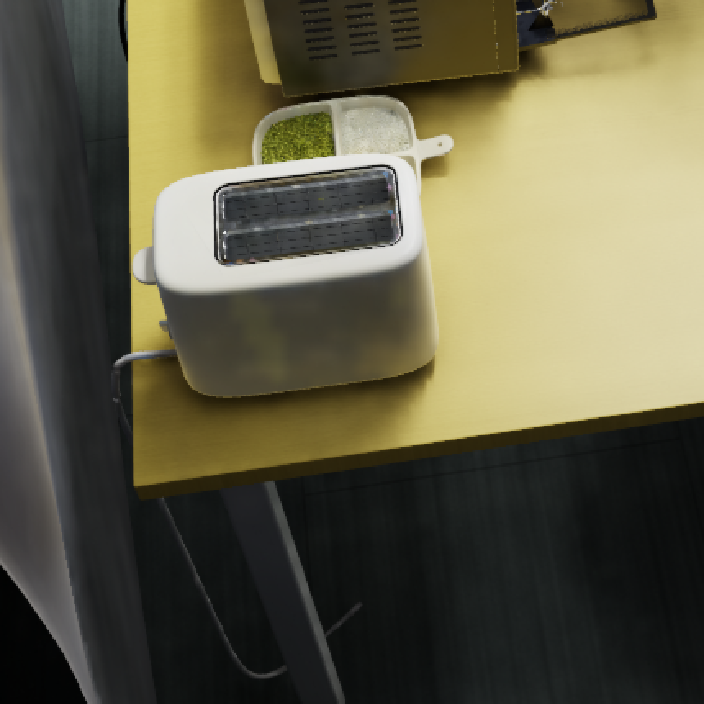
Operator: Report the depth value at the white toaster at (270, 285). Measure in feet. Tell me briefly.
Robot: Depth: 4.8 feet.
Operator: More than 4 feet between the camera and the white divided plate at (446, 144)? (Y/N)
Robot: Y
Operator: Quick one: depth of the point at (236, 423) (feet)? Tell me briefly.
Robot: Around 5.3 feet.
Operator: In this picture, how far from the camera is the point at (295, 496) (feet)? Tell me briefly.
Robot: It's 7.9 feet away.
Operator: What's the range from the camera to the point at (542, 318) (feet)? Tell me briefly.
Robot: Roughly 5.3 feet.
